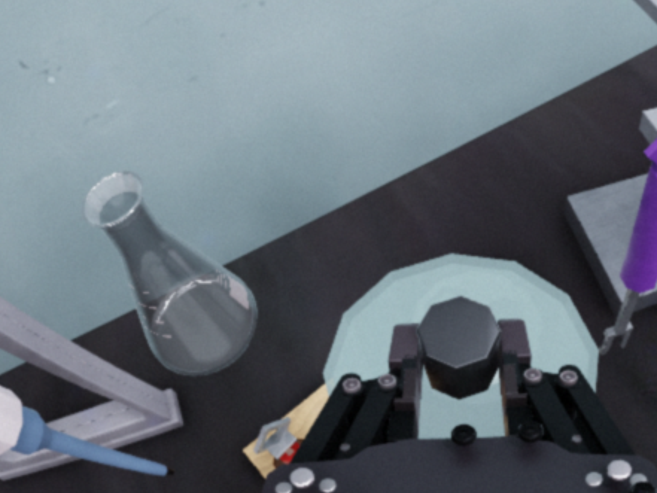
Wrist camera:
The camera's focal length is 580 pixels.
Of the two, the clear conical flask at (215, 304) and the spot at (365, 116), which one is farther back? spot at (365, 116)
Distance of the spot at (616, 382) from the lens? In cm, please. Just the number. 32.7
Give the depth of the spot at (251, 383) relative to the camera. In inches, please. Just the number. 15.2
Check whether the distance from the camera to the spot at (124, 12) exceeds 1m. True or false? False
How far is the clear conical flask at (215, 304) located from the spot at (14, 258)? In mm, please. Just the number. 418
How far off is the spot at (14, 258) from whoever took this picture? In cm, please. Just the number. 64.6
